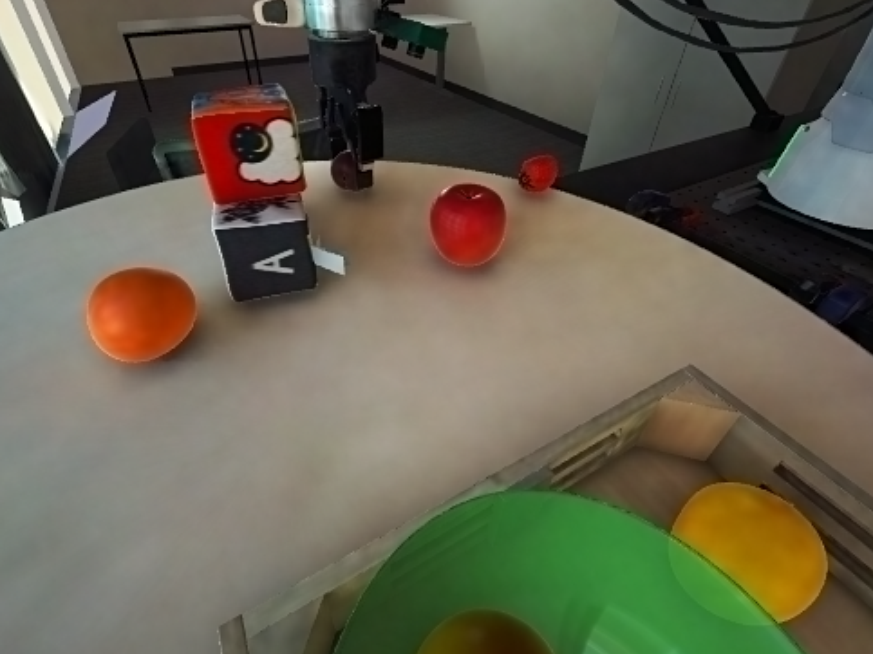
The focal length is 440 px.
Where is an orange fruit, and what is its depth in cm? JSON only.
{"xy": [141, 306], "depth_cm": 30.3}
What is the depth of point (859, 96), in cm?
49.7
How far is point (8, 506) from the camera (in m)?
0.253
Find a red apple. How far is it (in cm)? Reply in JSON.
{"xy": [479, 226], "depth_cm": 39.6}
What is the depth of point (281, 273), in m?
0.383
